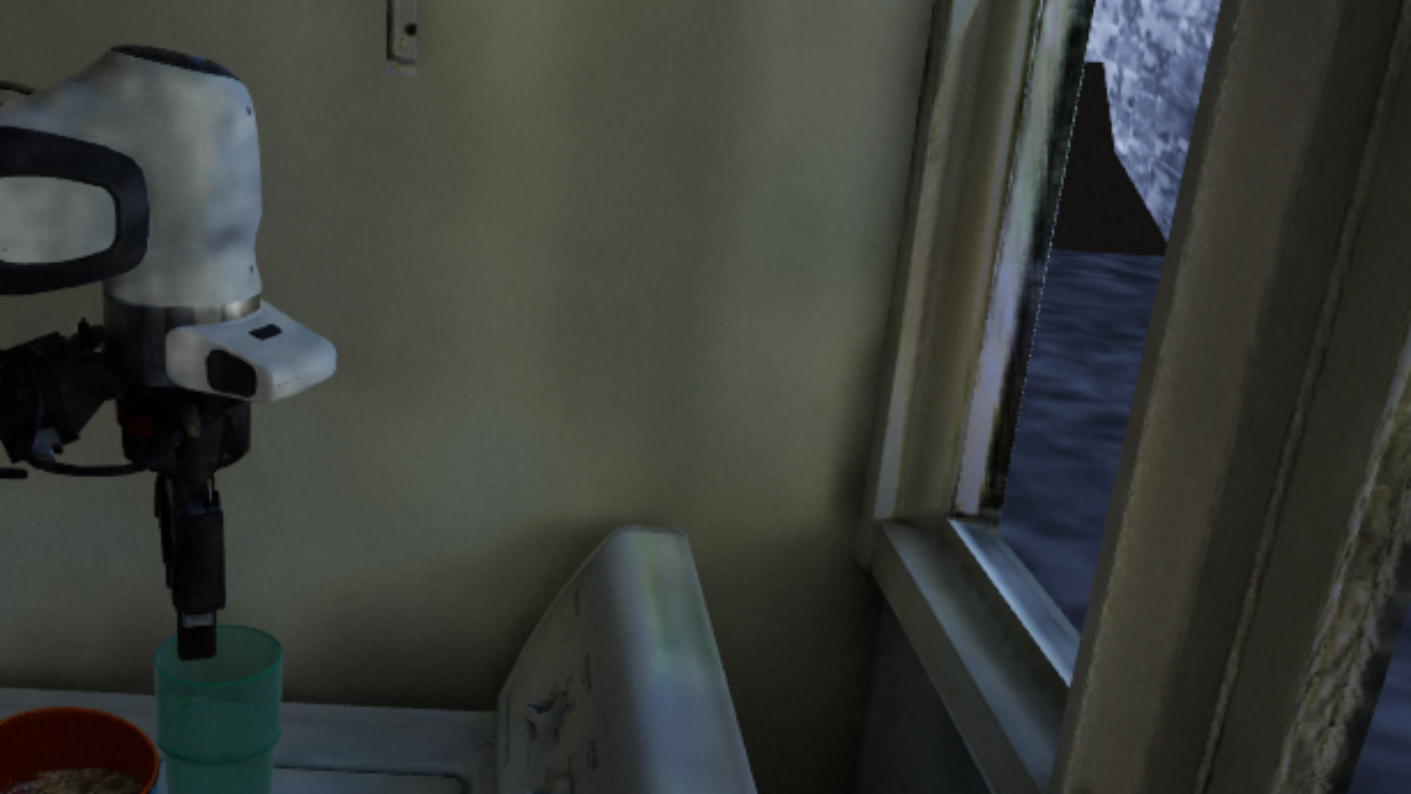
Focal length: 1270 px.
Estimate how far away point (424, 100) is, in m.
0.959
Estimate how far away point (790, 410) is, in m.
1.043
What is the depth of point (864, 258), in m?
1.000
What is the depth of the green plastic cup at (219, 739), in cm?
83.3
